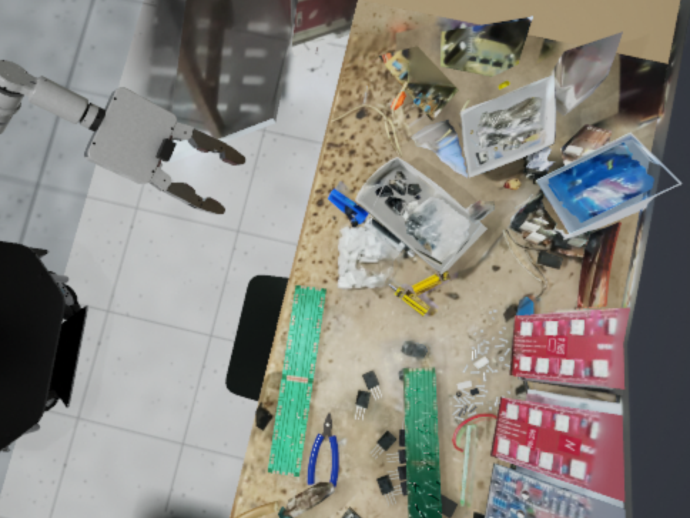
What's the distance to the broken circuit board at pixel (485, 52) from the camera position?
Roughly 1080 millimeters.
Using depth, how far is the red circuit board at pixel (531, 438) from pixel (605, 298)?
Roughly 244 millimeters.
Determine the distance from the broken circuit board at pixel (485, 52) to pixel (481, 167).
Roughly 203 millimeters.
